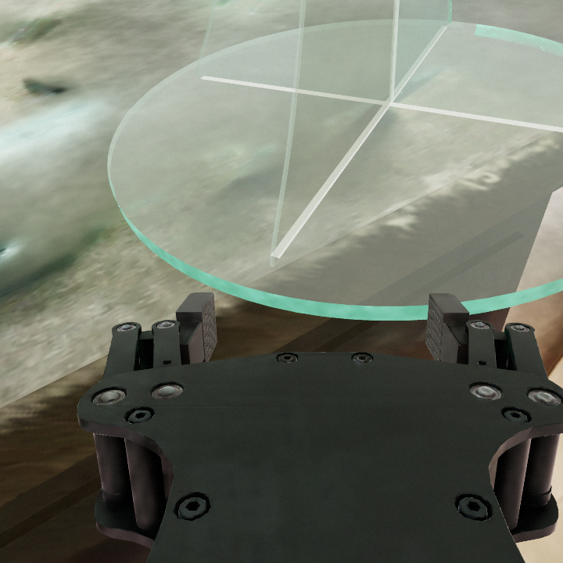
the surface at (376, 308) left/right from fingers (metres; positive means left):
-0.022
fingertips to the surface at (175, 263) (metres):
0.092
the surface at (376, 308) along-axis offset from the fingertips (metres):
0.028
